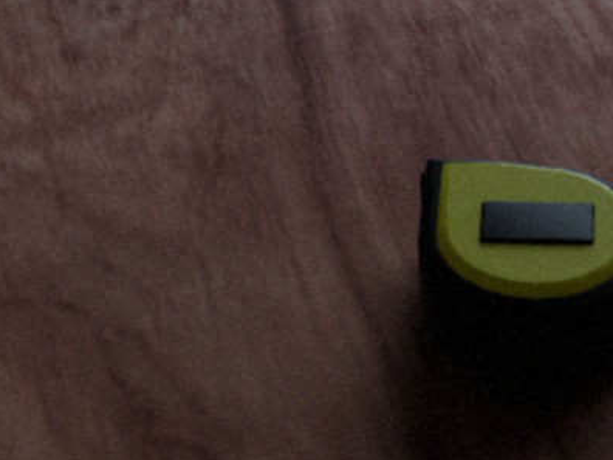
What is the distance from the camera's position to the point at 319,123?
75.2 cm

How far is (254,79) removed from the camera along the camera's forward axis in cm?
77.3

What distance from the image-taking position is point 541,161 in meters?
0.728

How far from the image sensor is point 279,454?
633 millimetres

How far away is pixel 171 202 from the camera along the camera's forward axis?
724mm

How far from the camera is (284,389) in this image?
2.142 feet

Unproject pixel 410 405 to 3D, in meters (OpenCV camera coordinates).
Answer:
(0.029, 0.049, 0.645)

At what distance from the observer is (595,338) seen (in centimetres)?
63.1

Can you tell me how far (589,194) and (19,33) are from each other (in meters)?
0.241

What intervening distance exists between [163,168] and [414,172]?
8.0 centimetres

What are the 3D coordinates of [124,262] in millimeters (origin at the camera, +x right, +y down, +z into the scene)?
(-55, 10, 702)

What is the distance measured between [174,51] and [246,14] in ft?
0.106

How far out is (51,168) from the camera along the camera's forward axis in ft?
2.433

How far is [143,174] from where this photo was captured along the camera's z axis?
0.736 m

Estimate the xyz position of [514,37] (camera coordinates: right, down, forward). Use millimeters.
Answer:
(71, -66, 784)
